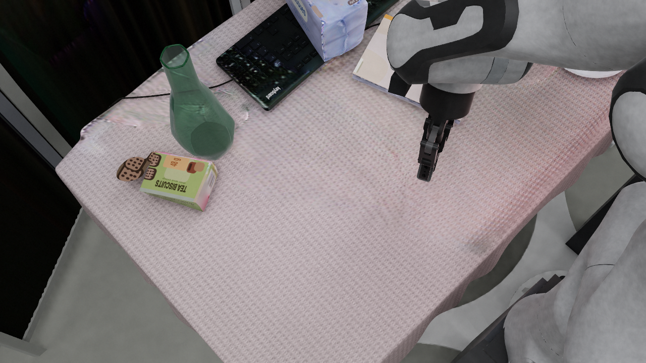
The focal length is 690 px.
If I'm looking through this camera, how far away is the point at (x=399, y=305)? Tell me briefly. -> Close to 1.08m.
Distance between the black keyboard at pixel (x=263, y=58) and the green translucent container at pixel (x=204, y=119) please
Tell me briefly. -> roughly 0.24m
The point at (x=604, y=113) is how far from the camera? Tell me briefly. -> Roughly 1.20m from the viewpoint.
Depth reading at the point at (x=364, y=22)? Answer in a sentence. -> The depth is 1.20m.
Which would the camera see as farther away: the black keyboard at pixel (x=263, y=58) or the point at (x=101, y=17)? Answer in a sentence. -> The point at (x=101, y=17) is the more distant one.
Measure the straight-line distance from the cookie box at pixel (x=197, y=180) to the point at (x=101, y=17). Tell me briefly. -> Best guess: 0.53m.
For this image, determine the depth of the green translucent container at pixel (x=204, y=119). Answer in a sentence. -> The green translucent container at pixel (x=204, y=119) sits about 1.06m away.
